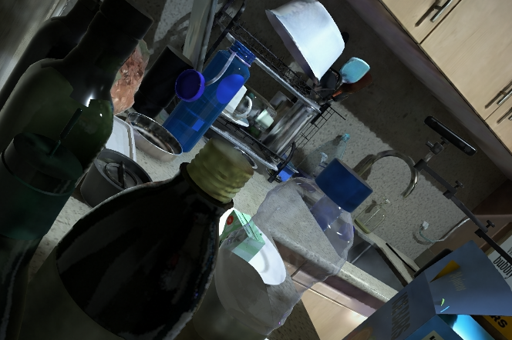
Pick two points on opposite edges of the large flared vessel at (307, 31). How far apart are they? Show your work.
Physical size ~ 21.6 cm
Edge pixels: (288, 2), (330, 65)
Apparent size = sqrt((330 - 288)**2 + (65 - 2)**2) = 76 px
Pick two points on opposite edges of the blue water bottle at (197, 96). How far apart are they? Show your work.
Physical size ~ 25.6 cm
Edge pixels: (169, 132), (240, 43)
Apparent size = sqrt((240 - 169)**2 + (132 - 43)**2) = 114 px
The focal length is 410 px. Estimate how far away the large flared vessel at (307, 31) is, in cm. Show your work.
Distance = focal length * physical size / apparent size = 410 * 21.6 / 76 = 116.5 cm
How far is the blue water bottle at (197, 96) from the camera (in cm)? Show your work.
Distance = focal length * physical size / apparent size = 410 * 25.6 / 114 = 92.1 cm
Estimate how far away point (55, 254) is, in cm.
23.8
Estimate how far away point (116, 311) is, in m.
0.216
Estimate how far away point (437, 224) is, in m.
1.999
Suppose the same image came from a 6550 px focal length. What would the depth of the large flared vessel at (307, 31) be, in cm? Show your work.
Distance = focal length * physical size / apparent size = 6550 * 21.6 / 76 = 1861.6 cm
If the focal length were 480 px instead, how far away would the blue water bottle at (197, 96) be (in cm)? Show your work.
Distance = focal length * physical size / apparent size = 480 * 25.6 / 114 = 107.8 cm
